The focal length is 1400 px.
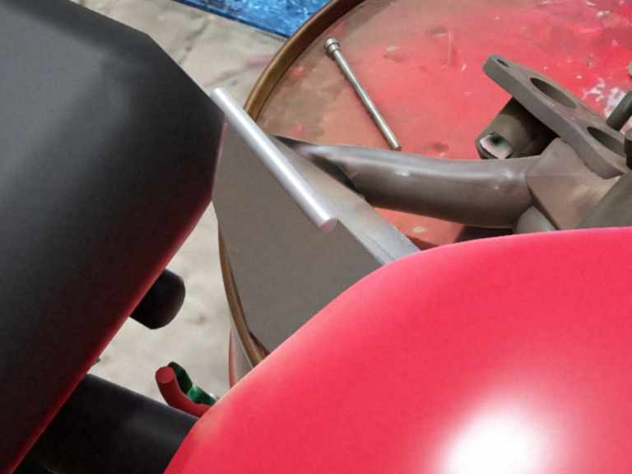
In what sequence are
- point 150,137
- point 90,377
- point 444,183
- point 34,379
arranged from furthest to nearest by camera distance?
1. point 444,183
2. point 90,377
3. point 150,137
4. point 34,379

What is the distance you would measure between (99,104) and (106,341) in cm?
8.6

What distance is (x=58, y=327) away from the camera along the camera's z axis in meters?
0.48

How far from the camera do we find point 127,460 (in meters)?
0.55

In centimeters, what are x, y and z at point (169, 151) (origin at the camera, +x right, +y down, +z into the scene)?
(-5.3, -3.1, 50.7)

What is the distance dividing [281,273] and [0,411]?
44.4 centimetres

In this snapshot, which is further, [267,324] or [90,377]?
[267,324]

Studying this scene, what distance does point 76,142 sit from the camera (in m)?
0.50

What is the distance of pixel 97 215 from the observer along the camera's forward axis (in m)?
0.49

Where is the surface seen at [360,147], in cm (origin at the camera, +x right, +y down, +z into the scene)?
(2.9, -5.9, 92.4)

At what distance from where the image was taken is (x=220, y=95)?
0.64m

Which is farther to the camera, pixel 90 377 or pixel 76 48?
pixel 90 377

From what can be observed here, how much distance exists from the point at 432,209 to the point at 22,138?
43.8 centimetres

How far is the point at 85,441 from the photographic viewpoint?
55.8cm

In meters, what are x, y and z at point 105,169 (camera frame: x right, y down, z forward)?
(-0.075, -0.024, 0.496)

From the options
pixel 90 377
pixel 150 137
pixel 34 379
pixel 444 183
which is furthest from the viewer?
pixel 444 183

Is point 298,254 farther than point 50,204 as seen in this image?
Yes

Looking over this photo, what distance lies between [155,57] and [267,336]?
15.83 inches

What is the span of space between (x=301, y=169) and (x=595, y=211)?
19.0 cm

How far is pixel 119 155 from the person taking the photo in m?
0.50

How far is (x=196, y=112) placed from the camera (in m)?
0.53

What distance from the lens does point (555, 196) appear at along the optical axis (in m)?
0.86
